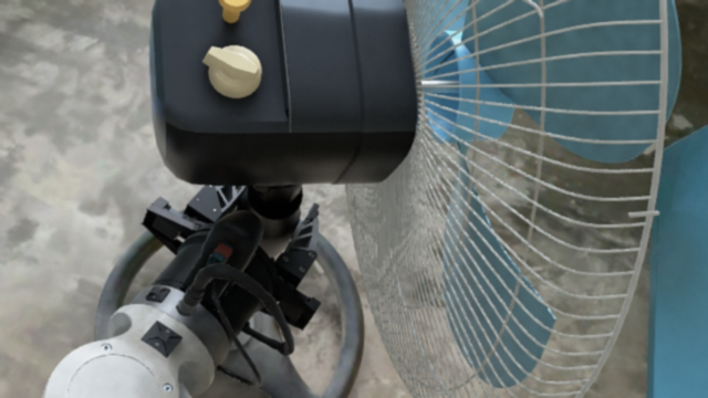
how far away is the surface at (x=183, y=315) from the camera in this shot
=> 20.4 in
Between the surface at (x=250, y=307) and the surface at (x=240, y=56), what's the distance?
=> 8.3 in
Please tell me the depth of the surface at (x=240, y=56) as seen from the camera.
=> 16.7 in
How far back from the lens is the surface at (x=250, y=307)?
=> 22.4 in
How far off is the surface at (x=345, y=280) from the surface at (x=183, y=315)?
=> 33.0 in
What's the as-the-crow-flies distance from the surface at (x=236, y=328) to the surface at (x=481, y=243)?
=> 7.1 in
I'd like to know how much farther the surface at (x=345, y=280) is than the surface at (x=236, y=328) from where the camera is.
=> 31.2 in
